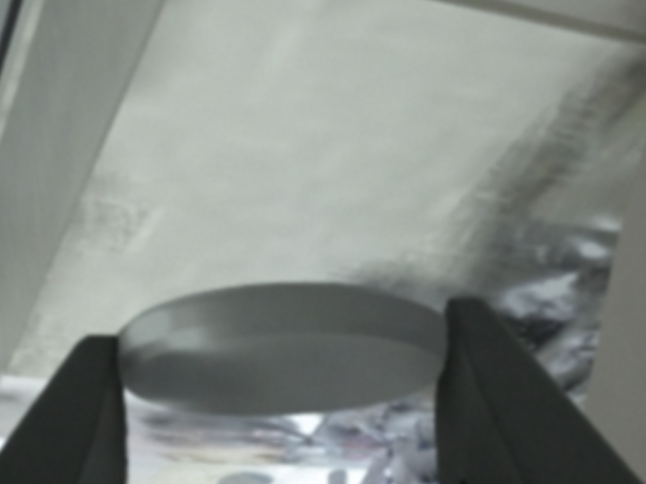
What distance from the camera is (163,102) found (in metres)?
0.257

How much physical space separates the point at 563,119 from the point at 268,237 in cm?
6.9

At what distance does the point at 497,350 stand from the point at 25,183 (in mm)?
291

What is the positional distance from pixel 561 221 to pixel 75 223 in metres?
0.101

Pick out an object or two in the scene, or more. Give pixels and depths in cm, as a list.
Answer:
- metal disc (254,343): 11.1 cm

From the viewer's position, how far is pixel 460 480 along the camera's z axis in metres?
0.111

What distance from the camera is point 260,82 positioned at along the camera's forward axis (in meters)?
0.253

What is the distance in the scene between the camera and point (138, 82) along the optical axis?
251 millimetres

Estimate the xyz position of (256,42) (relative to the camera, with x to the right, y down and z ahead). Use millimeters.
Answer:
(-11, -33, 243)

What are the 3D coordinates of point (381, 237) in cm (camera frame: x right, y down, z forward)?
(1.2, -0.1, 30.9)

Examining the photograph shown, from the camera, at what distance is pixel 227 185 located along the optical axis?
0.285 metres

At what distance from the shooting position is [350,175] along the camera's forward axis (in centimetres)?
28.5

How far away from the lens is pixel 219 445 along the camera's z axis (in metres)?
0.418

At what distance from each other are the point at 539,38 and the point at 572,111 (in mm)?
25

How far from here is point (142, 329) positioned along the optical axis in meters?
0.113
